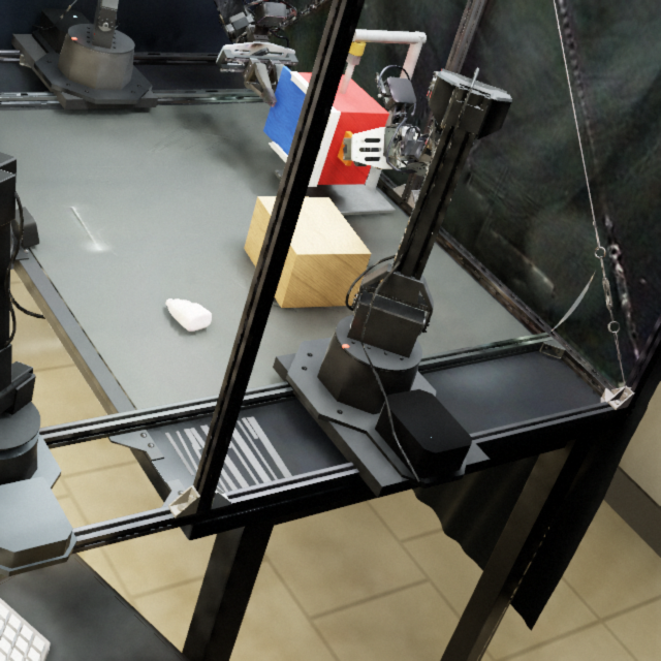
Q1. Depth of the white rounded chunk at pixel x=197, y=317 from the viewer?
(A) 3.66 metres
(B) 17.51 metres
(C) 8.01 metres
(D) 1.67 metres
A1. D

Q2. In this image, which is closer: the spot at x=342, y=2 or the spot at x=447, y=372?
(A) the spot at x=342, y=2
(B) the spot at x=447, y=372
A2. A

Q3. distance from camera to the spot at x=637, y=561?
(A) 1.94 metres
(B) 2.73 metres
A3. B

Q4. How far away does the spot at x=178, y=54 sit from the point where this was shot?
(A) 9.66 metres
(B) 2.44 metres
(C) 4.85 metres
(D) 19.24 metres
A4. B

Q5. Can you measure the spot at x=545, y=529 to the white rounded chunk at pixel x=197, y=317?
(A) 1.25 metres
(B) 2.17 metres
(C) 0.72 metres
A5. C

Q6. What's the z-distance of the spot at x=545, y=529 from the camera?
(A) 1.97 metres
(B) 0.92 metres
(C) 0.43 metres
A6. A

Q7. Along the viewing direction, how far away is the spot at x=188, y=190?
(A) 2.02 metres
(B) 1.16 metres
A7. A

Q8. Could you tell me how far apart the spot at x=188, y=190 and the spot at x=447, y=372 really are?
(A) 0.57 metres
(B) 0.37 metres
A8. A

